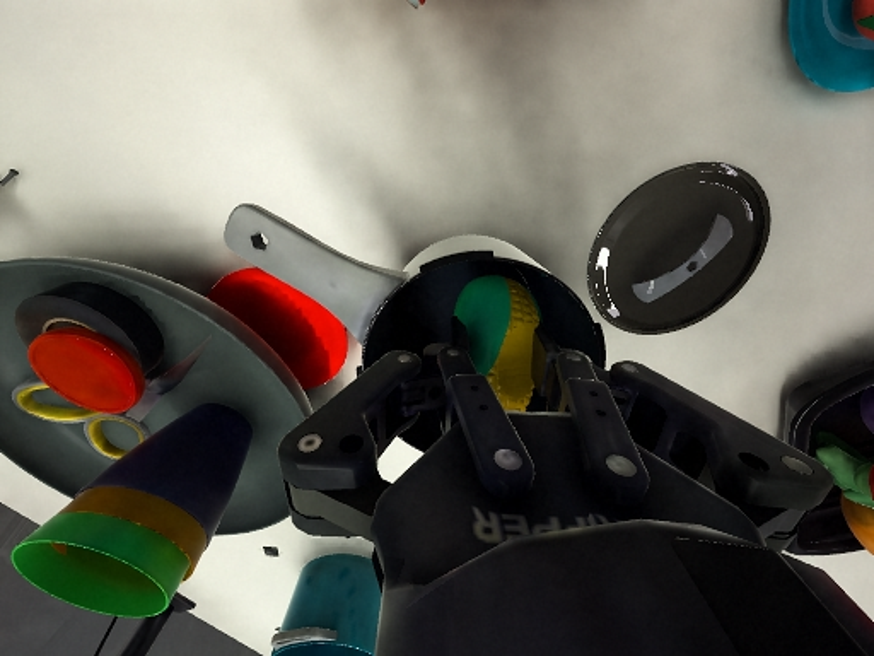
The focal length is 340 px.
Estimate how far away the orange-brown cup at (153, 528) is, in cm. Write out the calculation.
Physical size ≈ 7.1 cm
Endpoints: (83, 490), (201, 555)
Size in the image = √((201 - 83)² + (555 - 490)²) = 135 px
Distance = focal length × physical size / size in the image = 340 × 7.1 / 135 = 17.9 cm
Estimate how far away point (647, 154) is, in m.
0.193
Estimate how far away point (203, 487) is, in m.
0.203
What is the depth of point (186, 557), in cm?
18.8
